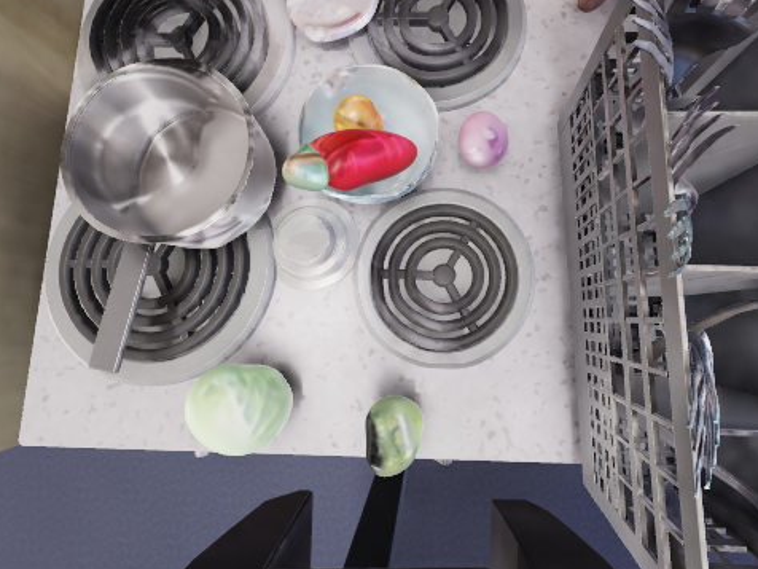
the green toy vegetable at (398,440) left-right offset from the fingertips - Left by 8 mm.
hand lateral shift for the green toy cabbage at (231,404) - Left by 93 mm.
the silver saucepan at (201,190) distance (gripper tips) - 239 mm.
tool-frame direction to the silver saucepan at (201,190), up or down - Up.
